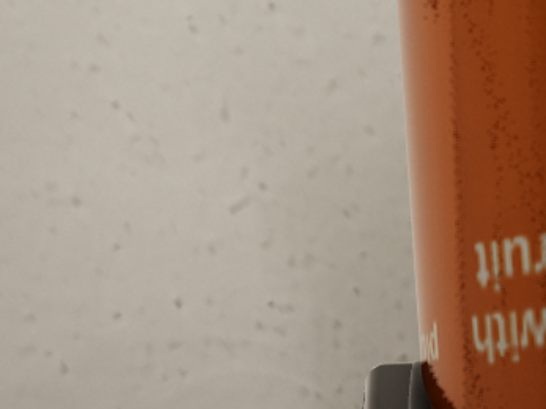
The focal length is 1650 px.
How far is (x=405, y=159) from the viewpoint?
0.362 meters

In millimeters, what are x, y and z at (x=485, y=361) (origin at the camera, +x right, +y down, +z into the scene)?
(18, 13, 138)

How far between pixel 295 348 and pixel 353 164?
0.044m

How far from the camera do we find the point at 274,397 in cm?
37.7

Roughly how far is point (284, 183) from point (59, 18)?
0.060m

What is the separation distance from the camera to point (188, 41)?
0.363 metres

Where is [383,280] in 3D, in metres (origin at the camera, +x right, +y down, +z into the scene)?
(0.024, 0.017, 0.368)

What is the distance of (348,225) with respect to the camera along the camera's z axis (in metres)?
0.367

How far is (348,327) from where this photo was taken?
1.219ft

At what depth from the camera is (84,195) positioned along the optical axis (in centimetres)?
37.3

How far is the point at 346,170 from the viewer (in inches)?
14.35

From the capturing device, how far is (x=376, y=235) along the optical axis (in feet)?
1.202

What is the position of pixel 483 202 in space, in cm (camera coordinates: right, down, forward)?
(1.8, 0.0, 13.8)

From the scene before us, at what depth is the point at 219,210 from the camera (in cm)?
37.0
